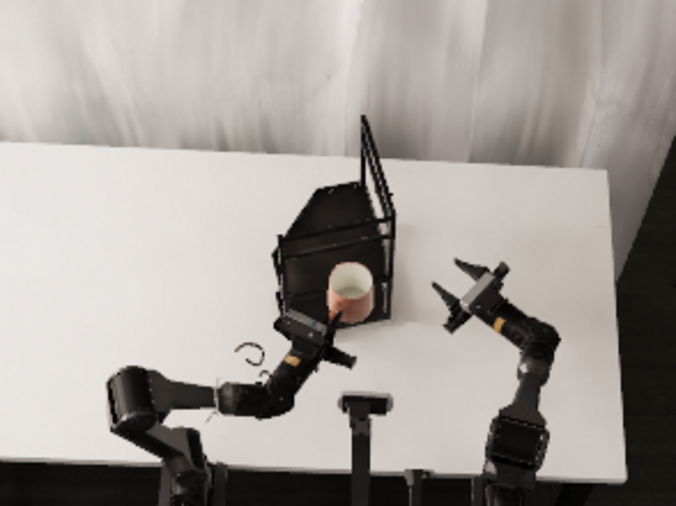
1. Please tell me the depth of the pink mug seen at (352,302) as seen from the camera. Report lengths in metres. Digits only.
2.19
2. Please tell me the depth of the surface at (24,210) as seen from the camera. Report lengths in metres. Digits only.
2.65
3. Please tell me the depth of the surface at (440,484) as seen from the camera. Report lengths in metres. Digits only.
3.09
